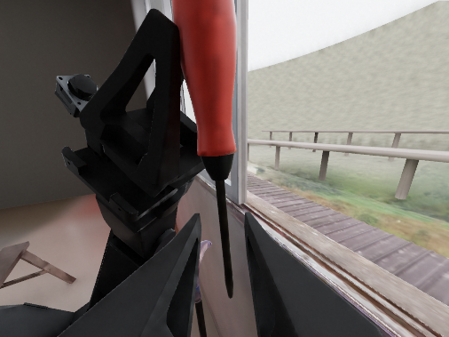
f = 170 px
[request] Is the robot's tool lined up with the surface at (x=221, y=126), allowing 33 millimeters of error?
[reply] No.
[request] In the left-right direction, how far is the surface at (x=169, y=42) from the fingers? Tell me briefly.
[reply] 21 millimeters left, roughly.
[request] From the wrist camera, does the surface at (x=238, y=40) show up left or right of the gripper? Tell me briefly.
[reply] Looks like right.
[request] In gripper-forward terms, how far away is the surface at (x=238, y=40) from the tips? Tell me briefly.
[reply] Something like 419 millimeters.
